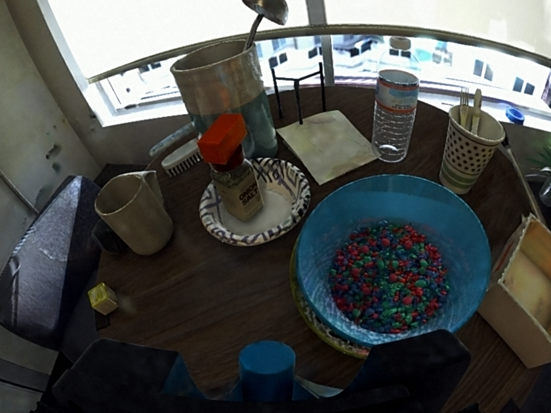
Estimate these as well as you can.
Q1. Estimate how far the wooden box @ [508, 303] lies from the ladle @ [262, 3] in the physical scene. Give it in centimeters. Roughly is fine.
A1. 42

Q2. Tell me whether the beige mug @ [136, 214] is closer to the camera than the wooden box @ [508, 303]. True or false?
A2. False

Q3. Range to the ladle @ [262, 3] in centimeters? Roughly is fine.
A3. 23

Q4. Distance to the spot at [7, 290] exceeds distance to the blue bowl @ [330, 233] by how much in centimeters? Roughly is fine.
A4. 41

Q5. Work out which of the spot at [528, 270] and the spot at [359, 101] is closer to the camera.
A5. spot at [528, 270]

